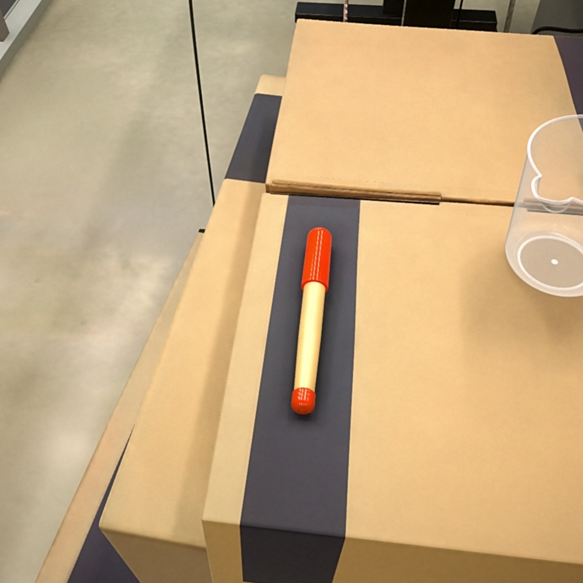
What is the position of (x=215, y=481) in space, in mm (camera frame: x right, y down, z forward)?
(-39, 97, 317)

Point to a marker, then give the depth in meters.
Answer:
(310, 297), 0.374 meters

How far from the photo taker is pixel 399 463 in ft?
1.061

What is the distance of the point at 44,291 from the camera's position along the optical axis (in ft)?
4.307

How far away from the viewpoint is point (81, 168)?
155.1 cm

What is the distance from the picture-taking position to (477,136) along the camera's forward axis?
1.637 ft

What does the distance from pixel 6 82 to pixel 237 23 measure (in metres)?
0.715

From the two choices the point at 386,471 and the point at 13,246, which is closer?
the point at 386,471

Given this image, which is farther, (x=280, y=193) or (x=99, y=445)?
(x=99, y=445)

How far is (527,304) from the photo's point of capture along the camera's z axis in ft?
1.273

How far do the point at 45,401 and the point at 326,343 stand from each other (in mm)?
932

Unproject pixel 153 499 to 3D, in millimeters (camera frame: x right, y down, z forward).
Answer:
(-94, 141, 421)

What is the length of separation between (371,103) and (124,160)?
1.165m

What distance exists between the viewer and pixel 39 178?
1.532m

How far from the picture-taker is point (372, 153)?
0.484 m

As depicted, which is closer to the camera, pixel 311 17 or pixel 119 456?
pixel 119 456

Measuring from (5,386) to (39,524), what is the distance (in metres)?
0.285

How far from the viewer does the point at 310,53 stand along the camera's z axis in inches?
22.41
